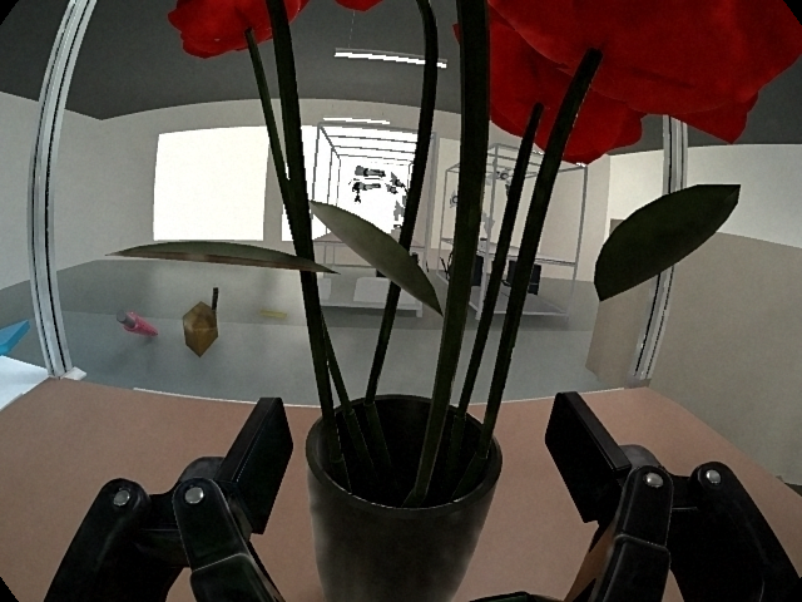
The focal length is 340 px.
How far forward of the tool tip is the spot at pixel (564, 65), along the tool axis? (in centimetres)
2.9 cm

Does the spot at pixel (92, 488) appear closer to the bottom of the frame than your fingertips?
Yep

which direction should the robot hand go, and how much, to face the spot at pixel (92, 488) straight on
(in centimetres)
Left by 33.1 cm and down by 18.4 cm

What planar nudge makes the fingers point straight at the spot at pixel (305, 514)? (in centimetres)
Left by 9.7 cm and down by 20.9 cm

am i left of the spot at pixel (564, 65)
Yep

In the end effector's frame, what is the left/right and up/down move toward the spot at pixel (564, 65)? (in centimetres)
Right by 5.7 cm and up by 12.3 cm

